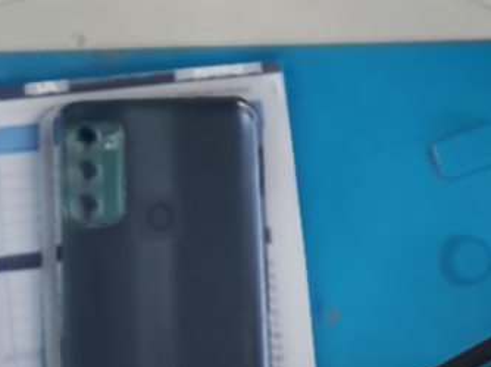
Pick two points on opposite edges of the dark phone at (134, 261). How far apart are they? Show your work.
Real span ~ 7.5 cm
Endpoints: (56, 265), (262, 257)
Apparent span = sqrt((262 - 56)**2 + (265 - 257)**2) = 206 px
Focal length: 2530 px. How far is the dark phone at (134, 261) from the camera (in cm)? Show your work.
Distance = focal length * real span / apparent span = 2530 * 7.5 / 206 = 92.1 cm
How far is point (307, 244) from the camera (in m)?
0.925
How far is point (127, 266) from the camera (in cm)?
91.4
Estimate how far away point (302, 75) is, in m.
0.930
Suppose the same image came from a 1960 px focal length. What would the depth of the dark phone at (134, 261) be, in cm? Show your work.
Distance = focal length * real span / apparent span = 1960 * 7.5 / 206 = 71.4 cm
